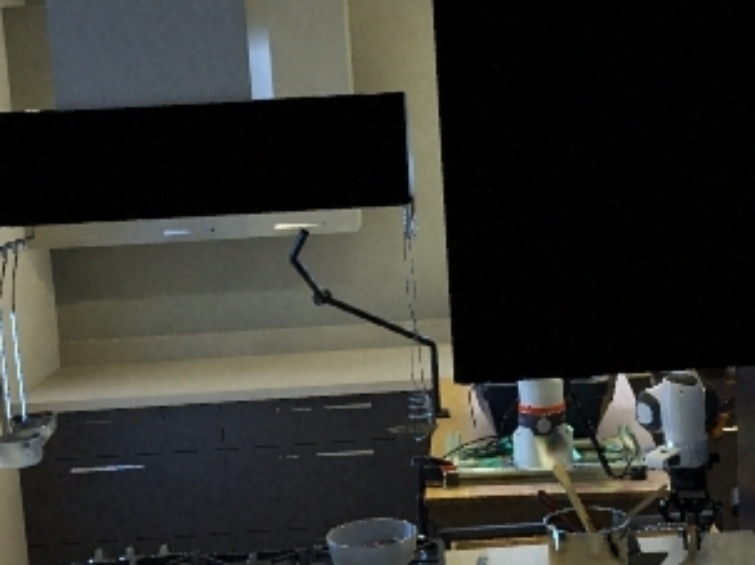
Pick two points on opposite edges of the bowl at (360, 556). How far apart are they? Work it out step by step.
Physical span ~ 16.8 cm
Edge pixels: (328, 546), (416, 546)
Apparent span = 416 - 328 = 88 px
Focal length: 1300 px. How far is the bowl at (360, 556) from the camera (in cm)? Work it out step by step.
Distance = focal length * physical span / apparent span = 1300 * 16.8 / 88 = 248.2 cm
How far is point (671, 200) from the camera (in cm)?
202.9
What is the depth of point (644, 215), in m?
2.03
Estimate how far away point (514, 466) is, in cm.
329.5
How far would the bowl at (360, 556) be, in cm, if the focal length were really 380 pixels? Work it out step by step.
Distance = focal length * physical span / apparent span = 380 * 16.8 / 88 = 72.5 cm
